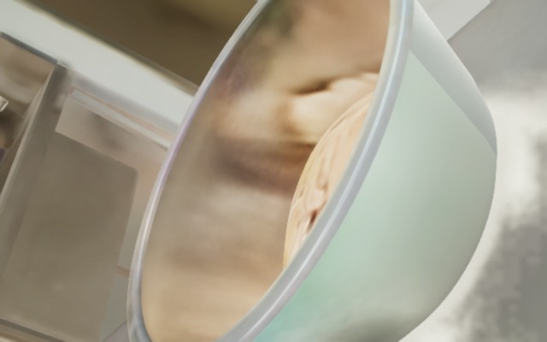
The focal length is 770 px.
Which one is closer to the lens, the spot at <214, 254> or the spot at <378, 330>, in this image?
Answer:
the spot at <378, 330>
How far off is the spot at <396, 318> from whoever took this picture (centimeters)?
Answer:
approx. 24.9 cm
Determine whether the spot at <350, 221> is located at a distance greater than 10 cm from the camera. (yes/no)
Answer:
yes
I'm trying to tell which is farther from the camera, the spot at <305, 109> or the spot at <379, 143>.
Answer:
the spot at <305, 109>
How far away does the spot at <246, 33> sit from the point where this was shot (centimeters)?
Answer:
approx. 34.5 cm
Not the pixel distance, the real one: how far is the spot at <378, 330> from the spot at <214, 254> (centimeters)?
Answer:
approx. 11.1 cm
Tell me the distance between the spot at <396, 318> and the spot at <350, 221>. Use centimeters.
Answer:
approx. 5.2 cm
